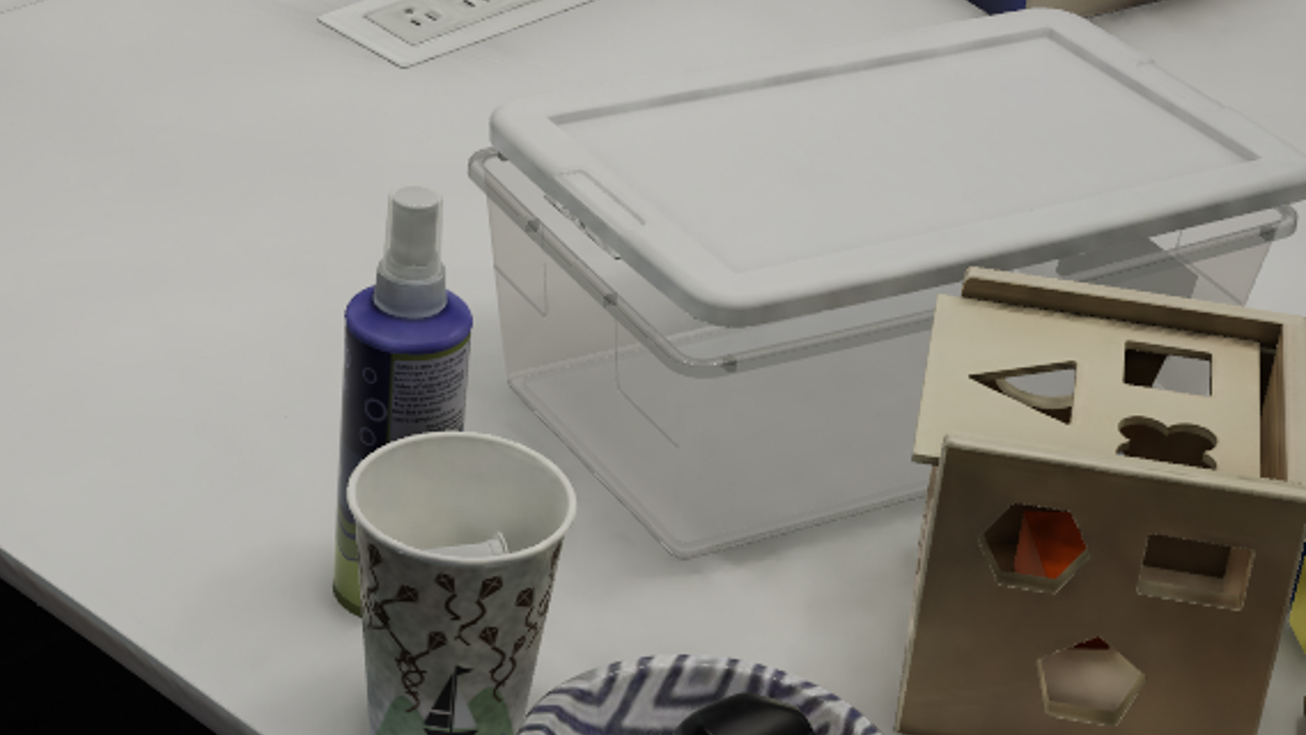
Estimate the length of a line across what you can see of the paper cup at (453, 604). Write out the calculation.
True size ≈ 7.2 cm
Edge pixels: (360, 604), (547, 604)
Size in the image = 547 - 360 = 187 px
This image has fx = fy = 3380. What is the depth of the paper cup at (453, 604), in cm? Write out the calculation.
Depth = focal length * true size / size in the image = 3380 * 7.2 / 187 = 130.1 cm
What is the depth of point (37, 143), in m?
1.74
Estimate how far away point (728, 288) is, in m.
1.39
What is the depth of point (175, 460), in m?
1.50
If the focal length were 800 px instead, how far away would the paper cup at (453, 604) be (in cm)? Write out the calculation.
Depth = focal length * true size / size in the image = 800 * 7.2 / 187 = 30.8 cm
